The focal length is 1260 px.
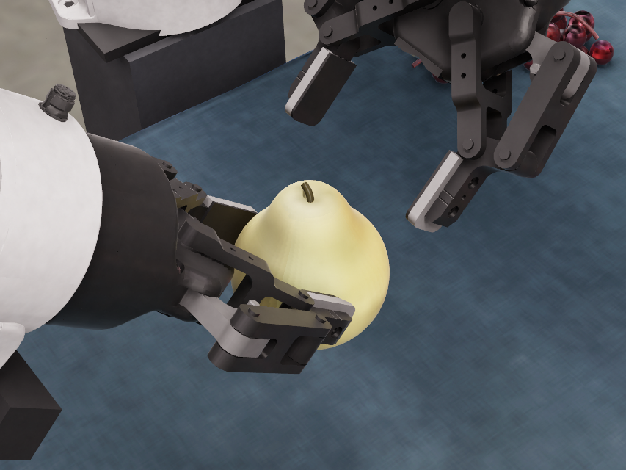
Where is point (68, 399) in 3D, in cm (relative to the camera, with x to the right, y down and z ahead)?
(-14.7, 9.9, 75.7)

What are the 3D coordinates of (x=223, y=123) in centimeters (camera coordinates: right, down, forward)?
(-6.5, -8.2, 91.9)

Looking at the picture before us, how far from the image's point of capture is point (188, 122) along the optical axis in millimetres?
920

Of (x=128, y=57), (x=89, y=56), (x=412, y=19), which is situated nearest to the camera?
(x=412, y=19)

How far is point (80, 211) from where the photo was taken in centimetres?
43.1

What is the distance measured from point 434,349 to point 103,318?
336mm

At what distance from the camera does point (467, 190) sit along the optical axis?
1.830ft

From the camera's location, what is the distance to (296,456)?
0.724 meters

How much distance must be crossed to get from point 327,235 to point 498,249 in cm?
28.9

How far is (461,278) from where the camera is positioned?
810 millimetres

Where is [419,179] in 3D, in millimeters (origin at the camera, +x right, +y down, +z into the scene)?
(74, -39, 872)

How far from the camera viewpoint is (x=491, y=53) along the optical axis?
1.803 ft

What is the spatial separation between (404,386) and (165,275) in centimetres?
30.7

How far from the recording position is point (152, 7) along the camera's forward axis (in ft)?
3.193

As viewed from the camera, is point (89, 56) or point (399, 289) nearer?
point (399, 289)

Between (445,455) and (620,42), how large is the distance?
401mm

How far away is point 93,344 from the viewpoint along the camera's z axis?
0.785m

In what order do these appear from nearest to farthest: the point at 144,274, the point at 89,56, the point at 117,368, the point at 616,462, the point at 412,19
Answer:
the point at 144,274, the point at 412,19, the point at 616,462, the point at 117,368, the point at 89,56

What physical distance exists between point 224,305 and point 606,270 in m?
0.387

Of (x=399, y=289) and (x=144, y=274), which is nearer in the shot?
(x=144, y=274)

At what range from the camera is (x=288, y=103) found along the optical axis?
0.613 metres

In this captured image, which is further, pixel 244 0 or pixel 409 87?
pixel 244 0

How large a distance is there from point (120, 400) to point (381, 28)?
11.60 inches
